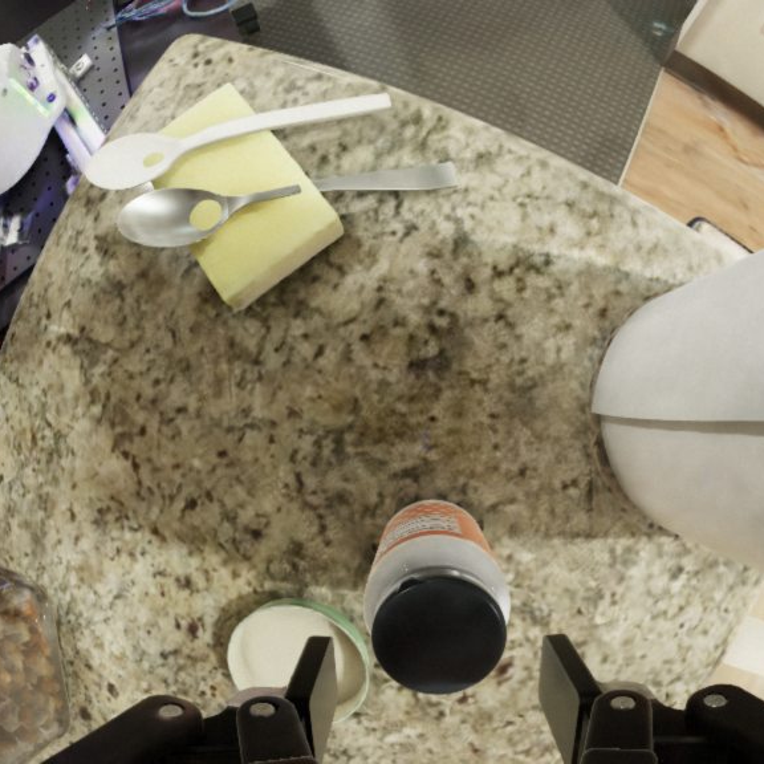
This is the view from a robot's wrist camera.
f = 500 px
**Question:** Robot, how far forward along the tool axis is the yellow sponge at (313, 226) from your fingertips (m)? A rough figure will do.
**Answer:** The yellow sponge at (313, 226): 0.09 meters.

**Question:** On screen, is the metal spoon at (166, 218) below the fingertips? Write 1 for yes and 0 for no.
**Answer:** 0.

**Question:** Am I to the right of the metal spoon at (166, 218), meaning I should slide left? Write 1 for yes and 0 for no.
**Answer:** 1

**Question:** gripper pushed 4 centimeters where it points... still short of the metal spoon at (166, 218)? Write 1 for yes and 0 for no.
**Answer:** 1

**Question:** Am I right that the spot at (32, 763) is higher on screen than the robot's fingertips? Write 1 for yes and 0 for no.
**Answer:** 0.

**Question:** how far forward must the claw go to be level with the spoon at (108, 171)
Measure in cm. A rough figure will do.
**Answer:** 8 centimeters more.

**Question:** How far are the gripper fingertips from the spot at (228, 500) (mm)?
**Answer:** My estimate: 154 millimeters.

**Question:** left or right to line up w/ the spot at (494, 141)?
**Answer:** My answer: right.

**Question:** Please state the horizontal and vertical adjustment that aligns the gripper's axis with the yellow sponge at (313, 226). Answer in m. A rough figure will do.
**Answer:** Shift 0.05 meters to the left and 0.16 meters up.

